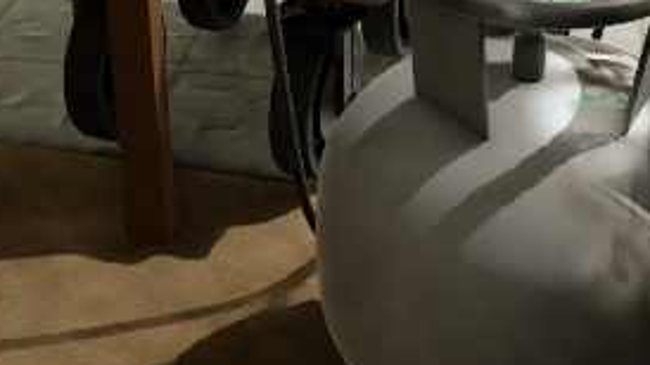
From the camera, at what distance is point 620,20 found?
1.083 metres

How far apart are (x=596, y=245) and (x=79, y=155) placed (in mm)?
816

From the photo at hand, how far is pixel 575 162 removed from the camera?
114.6cm

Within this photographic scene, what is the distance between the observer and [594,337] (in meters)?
1.150

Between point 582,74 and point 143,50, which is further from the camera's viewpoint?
point 143,50

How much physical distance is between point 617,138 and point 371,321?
0.242 m

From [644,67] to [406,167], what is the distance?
19.2cm

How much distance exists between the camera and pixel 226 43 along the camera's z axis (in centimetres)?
201.5

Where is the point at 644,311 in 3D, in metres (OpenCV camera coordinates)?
(0.239, 0.097, 1.151)

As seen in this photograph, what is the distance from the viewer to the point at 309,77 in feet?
5.178

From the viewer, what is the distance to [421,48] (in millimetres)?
1183

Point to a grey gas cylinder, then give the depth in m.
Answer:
(549, 349), 1.152 m

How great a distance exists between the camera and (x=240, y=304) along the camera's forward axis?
1.524m

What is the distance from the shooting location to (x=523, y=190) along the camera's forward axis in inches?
44.73

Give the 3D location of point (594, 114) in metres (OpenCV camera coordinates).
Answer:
(0.207, -0.052, 1.178)

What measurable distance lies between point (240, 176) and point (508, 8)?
698 mm
